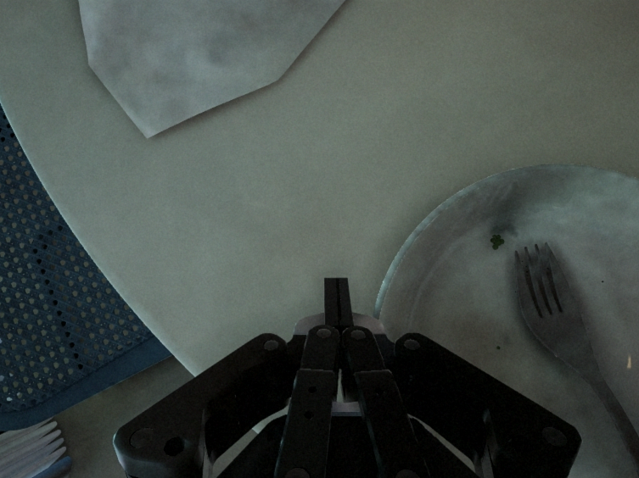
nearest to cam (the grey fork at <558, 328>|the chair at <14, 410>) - The grey fork.
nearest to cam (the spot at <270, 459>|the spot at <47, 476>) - The spot at <270, 459>.
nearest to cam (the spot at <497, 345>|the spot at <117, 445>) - The spot at <117, 445>.
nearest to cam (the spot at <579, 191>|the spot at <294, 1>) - The spot at <579, 191>.
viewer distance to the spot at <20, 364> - 0.517 meters.
